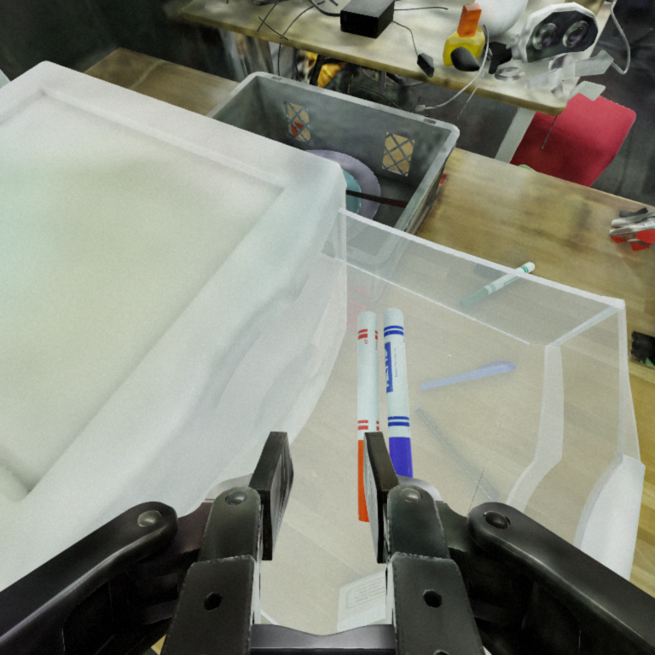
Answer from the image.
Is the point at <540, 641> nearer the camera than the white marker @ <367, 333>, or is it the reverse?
the point at <540, 641>
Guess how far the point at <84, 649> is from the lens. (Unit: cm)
6.3 cm
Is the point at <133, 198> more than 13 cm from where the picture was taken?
yep
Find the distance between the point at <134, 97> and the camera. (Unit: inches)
9.8 in
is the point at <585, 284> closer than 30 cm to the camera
nope
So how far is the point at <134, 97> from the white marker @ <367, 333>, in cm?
26.1 cm
